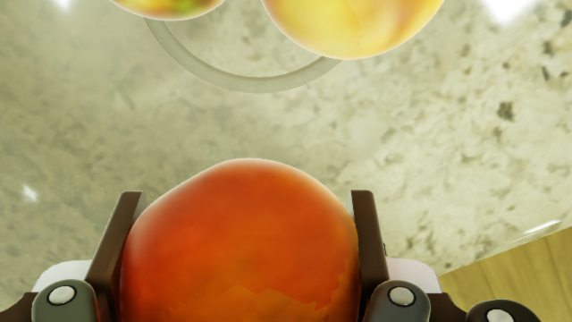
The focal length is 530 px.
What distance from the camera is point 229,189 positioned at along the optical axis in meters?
0.118

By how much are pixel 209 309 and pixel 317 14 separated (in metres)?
0.086

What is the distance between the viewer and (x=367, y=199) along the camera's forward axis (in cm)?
14.1

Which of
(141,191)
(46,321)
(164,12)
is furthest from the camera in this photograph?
(164,12)

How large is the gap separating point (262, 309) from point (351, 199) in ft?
0.151

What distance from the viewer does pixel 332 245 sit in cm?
11.6

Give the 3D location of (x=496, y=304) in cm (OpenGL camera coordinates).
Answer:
(4.1, -2.8, -10.5)

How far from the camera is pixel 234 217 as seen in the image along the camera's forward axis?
0.366 ft

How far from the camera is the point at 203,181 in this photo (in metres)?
0.122

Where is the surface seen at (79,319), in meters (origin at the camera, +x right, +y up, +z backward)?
(-0.039, -0.030, -0.101)

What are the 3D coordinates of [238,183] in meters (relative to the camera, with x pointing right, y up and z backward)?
(-0.011, -0.005, -0.119)

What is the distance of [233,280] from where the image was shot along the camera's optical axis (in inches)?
4.18

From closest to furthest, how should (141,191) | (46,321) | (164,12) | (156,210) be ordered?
(46,321)
(156,210)
(141,191)
(164,12)

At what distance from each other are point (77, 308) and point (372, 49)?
0.108m

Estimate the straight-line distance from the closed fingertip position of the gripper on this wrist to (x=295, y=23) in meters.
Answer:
0.056

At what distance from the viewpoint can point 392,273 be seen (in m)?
0.121

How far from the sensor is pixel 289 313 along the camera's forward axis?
10.7 centimetres

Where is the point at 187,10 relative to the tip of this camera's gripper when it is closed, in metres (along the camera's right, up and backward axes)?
(-0.020, 0.061, -0.010)

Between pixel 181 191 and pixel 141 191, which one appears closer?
pixel 181 191

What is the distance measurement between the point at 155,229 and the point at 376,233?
2.05 inches

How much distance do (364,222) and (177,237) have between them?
4.7 cm

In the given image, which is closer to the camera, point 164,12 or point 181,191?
point 181,191

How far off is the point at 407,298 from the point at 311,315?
20 mm

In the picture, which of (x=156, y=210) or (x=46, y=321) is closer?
(x=46, y=321)

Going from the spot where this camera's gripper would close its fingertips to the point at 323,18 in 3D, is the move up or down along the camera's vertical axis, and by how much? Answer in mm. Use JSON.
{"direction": "up", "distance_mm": 54}

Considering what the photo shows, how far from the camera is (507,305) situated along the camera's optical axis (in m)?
0.105

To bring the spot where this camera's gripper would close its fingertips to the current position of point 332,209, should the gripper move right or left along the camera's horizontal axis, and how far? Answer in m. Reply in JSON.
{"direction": "right", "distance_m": 0.022}
